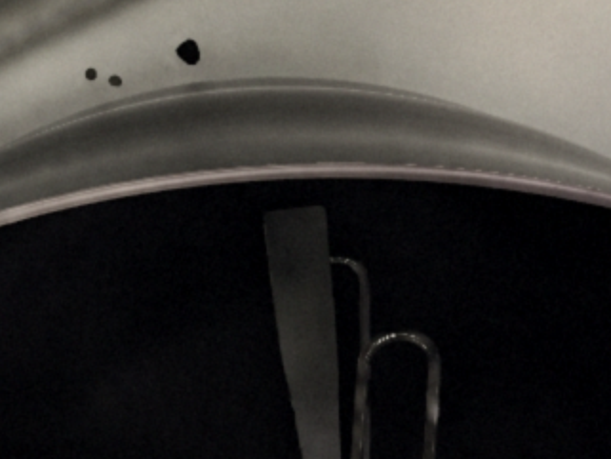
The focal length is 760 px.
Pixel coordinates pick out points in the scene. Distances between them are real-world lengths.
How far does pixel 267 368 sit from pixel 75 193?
0.421ft

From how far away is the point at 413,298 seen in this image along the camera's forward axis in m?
0.19

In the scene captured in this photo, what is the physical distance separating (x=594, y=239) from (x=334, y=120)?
100 mm

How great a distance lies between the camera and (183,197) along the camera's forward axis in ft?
0.58

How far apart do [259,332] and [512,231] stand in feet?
0.21

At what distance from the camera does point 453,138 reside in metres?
0.10

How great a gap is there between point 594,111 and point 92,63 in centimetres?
11.6

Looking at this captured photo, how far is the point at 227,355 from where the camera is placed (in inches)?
7.57

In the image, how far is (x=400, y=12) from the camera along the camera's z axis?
0.17 metres

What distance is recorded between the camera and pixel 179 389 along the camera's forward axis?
0.19 meters

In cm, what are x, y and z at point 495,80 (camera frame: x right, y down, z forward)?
(4.3, -3.4, 17.9)

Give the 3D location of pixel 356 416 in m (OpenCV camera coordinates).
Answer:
(0.010, 0.037, 0.153)

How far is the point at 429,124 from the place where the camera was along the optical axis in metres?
0.11

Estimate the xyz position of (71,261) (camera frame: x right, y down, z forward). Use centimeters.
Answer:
(-5.7, 0.8, 18.1)

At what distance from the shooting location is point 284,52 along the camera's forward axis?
172 mm

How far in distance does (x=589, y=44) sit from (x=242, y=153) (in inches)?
4.98

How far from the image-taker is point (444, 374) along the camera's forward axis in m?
0.20
